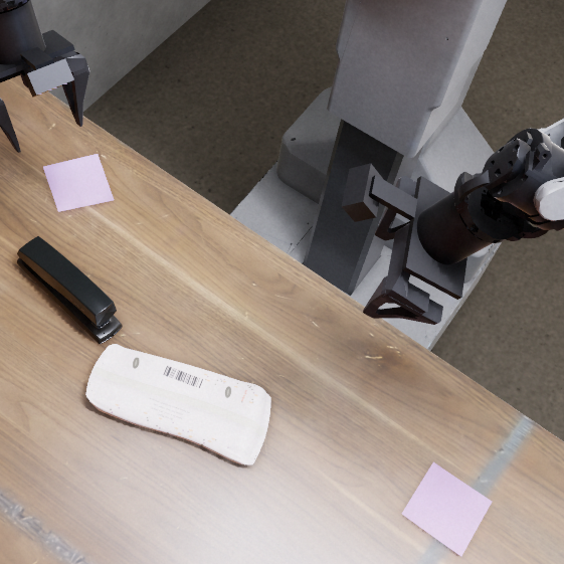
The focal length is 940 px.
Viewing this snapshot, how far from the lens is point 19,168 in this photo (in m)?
1.234

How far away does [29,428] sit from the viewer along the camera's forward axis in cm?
104.8

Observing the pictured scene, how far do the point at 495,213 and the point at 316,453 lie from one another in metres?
0.380

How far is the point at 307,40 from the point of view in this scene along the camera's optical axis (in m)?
2.626

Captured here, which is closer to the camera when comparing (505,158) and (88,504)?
(505,158)

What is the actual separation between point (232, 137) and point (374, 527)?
1.543 meters

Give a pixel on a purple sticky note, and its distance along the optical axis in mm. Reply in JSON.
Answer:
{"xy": [88, 173], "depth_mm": 1240}

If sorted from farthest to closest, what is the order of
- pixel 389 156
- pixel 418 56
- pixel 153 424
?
pixel 389 156, pixel 418 56, pixel 153 424

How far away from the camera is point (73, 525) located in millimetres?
997

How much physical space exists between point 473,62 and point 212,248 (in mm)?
527

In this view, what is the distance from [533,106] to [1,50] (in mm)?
1883

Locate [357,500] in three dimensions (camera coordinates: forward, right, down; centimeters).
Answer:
(105.3, 8.6, 24.7)

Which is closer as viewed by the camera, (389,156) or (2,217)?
(2,217)

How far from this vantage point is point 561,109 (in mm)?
2603

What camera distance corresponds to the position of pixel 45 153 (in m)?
1.252

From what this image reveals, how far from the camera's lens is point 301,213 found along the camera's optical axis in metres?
2.021

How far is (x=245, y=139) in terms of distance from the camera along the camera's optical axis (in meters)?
2.424

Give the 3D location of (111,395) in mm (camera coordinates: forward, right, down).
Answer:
(1064, -197, 131)

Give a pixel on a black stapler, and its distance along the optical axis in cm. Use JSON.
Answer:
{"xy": [69, 280], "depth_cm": 109.2}
